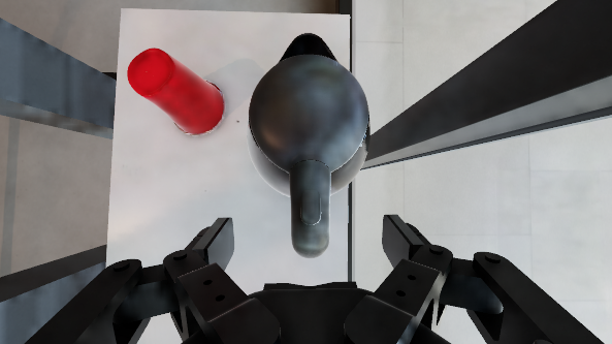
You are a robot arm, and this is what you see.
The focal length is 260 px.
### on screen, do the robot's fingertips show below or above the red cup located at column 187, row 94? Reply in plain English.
The robot's fingertips appear below the red cup located at column 187, row 94 in the picture.

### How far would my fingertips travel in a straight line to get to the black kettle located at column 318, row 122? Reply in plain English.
The distance separating the black kettle located at column 318, row 122 from the fingertips is 104 millimetres.

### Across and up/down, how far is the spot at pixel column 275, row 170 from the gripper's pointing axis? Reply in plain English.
The alignment correction needed for the spot at pixel column 275, row 170 in gripper coordinates is 32 millimetres left and 10 millimetres up.

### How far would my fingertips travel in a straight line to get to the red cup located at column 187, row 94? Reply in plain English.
The distance separating the red cup located at column 187, row 94 from the fingertips is 293 millimetres.

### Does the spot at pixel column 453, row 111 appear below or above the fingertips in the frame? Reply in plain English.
The spot at pixel column 453, row 111 appears above the fingertips in the frame.

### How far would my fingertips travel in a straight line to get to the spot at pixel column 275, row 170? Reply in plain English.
The distance separating the spot at pixel column 275, row 170 from the fingertips is 111 millimetres.

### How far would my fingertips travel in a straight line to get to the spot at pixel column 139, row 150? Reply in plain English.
The distance separating the spot at pixel column 139, row 150 from the fingertips is 409 millimetres.

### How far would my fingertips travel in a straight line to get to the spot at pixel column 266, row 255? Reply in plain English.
The distance separating the spot at pixel column 266, row 255 from the fingertips is 308 millimetres.

